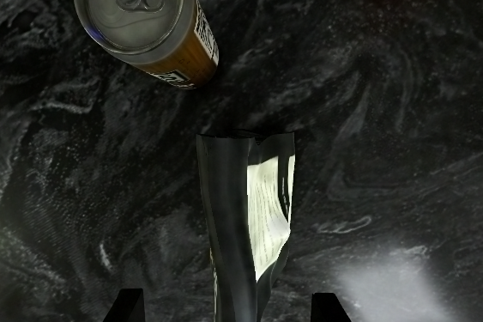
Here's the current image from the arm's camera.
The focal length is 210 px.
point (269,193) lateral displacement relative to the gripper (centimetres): 3.0 to the right
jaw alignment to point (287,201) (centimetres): 4.9 to the right, 0.1 up
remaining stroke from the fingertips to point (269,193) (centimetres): 7.3
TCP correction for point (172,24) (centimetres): 2.7 to the left, 11.3 up
